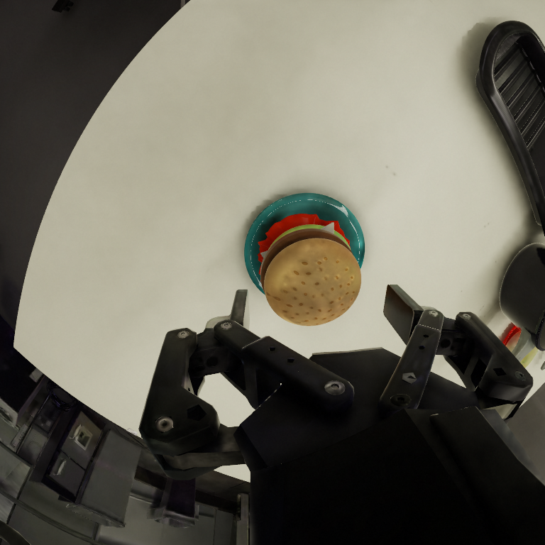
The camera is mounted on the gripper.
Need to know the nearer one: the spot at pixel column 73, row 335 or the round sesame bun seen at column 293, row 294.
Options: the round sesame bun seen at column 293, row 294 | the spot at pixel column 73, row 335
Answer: the round sesame bun seen at column 293, row 294
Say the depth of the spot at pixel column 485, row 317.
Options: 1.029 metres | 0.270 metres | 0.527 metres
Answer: 0.270 metres
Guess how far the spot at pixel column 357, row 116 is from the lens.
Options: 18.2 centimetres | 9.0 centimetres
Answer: 18.2 centimetres
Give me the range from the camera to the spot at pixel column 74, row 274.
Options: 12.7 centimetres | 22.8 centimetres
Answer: 22.8 centimetres
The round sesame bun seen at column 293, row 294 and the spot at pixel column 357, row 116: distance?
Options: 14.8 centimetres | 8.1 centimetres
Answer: 14.8 centimetres
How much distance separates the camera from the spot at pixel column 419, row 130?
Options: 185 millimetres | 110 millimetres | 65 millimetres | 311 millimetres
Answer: 185 millimetres
